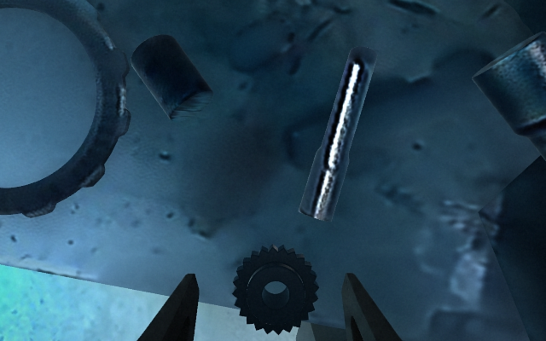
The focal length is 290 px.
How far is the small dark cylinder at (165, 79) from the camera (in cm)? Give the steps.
Actual size ≈ 2.3 cm
Opposite edges: (150, 91), (191, 62)
Apparent size = sqrt((191 - 150)^2 + (91 - 62)^2) = 50 px
Depth = focal length * actual size / apparent size = 290 * 2.3 / 50 = 13.3 cm
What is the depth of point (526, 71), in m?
0.108
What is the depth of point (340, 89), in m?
0.138
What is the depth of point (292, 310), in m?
0.128
